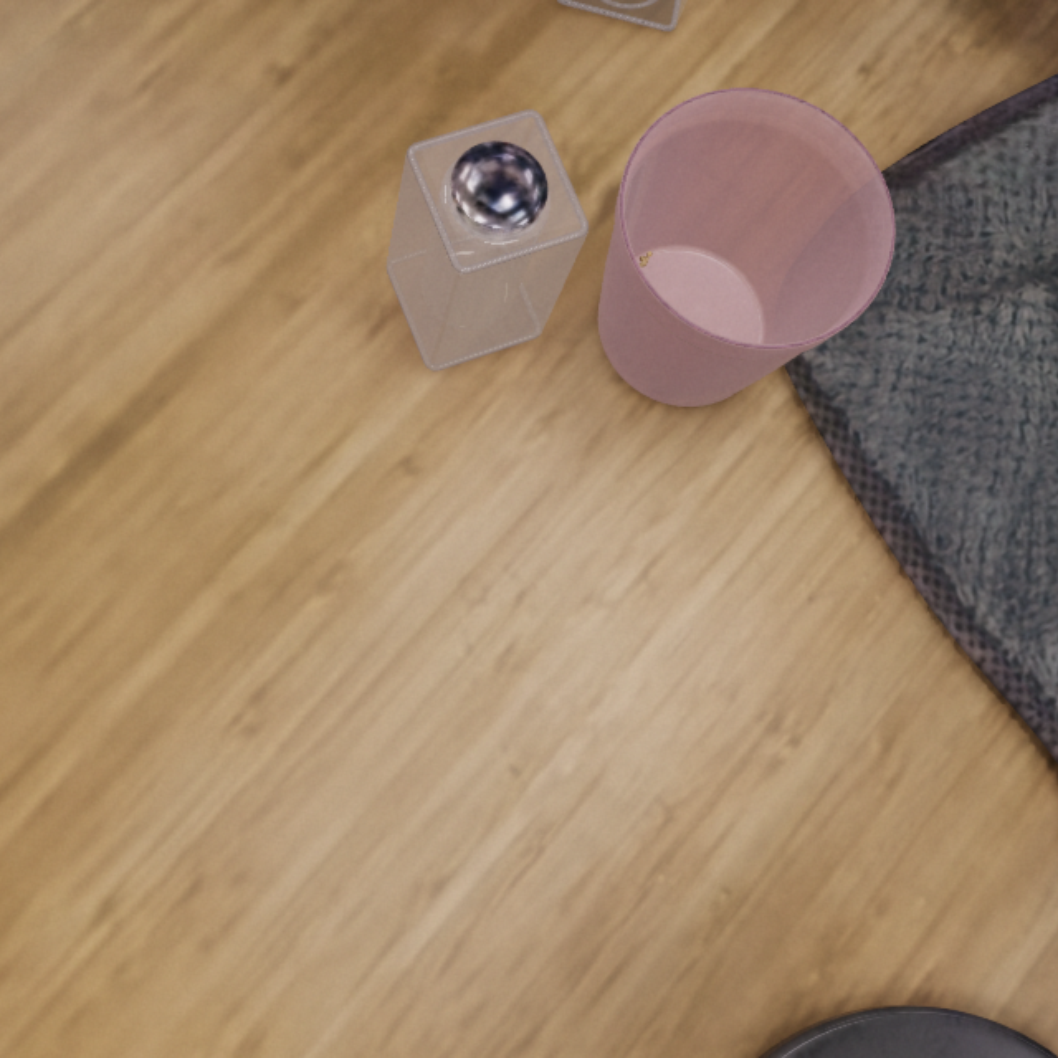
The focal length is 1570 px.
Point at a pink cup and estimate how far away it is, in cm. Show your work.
Location: (769, 197)
Opposite edges: (598, 312), (869, 153)
Size in the image = √((869 - 598)² + (312 - 153)²) = 314 px
Actual size ≈ 8.8 cm
Distance = focal length · actual size / size in the image = 1570 · 8.8 / 314 = 44.0 cm
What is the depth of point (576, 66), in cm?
51.3
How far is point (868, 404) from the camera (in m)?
0.492
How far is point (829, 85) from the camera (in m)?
0.525
